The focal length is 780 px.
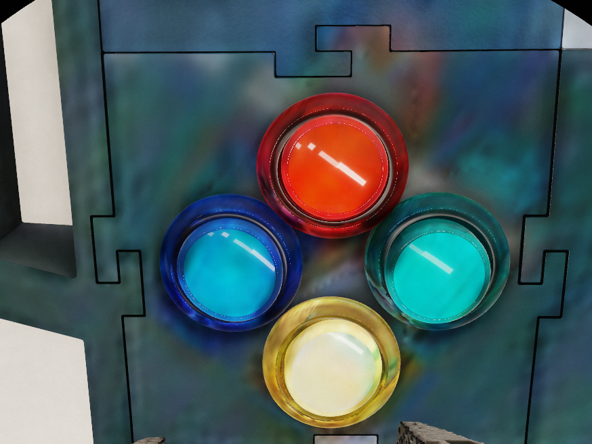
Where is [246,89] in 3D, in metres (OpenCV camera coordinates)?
(-0.011, -0.029, 0.174)

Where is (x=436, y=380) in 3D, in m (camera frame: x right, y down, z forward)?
(0.035, 0.039, 0.192)

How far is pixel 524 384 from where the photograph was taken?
0.630ft

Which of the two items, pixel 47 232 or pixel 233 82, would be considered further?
pixel 47 232

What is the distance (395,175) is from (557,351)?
6.1cm

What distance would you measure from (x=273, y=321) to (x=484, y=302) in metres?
0.050

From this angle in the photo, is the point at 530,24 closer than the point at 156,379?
Yes

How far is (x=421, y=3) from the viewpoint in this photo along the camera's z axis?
0.170 m

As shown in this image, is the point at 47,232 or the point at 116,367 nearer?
the point at 116,367

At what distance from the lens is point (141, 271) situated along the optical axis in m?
0.185

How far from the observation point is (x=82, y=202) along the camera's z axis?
18.1 centimetres

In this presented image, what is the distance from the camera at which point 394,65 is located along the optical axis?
0.173 meters

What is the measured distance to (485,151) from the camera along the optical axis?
178mm

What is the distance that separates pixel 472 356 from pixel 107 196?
0.313 feet

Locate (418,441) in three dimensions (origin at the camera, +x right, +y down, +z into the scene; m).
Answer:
(0.021, 0.037, 0.132)

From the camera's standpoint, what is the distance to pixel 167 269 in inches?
7.11

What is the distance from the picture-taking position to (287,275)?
0.180 m

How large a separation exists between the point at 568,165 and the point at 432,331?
5.0 cm

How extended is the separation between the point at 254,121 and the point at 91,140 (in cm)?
3.7

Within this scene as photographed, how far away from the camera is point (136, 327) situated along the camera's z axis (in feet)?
0.618

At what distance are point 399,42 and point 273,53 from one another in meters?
0.028
